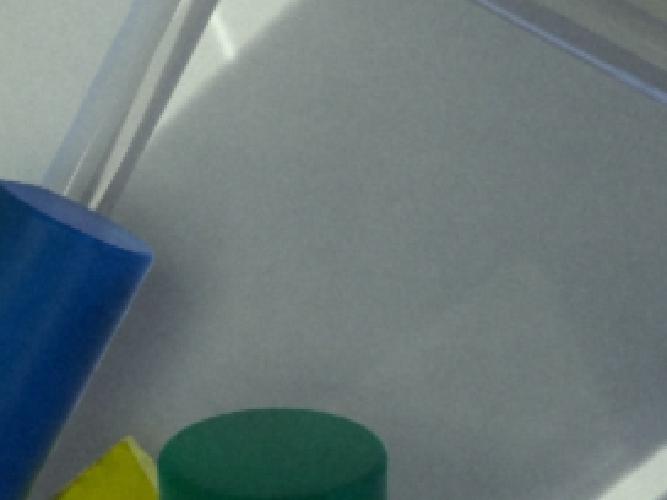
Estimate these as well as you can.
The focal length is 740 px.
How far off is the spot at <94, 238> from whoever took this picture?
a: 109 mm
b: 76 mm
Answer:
a
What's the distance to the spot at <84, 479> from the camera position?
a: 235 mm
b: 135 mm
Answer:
b
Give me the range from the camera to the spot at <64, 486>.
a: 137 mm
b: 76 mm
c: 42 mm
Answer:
a
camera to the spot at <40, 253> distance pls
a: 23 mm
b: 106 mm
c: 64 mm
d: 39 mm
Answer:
b
